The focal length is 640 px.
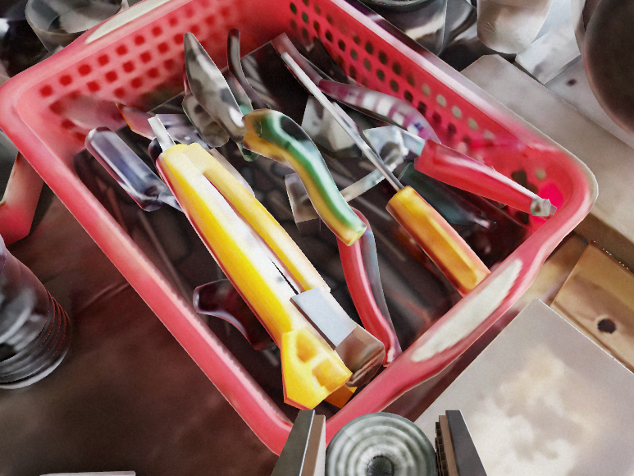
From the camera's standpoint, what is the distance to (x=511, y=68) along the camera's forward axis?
420mm

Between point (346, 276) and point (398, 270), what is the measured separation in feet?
0.11

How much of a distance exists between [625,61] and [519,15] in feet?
0.42

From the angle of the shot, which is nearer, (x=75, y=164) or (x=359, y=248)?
(x=359, y=248)

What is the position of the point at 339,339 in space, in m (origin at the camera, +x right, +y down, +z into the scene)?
(0.011, 0.046, 0.293)

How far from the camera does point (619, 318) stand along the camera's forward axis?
0.34 metres

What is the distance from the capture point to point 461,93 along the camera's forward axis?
0.36 meters

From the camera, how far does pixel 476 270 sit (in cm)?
32.7

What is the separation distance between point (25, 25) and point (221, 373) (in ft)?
1.13

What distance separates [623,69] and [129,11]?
0.30 meters

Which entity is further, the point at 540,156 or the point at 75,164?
the point at 75,164

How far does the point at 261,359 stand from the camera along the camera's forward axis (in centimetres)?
33.5

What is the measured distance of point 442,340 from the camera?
28.2cm

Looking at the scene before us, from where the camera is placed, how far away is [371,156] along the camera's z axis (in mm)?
358

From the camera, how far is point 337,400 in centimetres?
30.8

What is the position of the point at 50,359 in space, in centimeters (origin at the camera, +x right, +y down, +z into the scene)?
(-14.1, 6.5, 35.9)

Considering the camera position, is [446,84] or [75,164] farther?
[75,164]
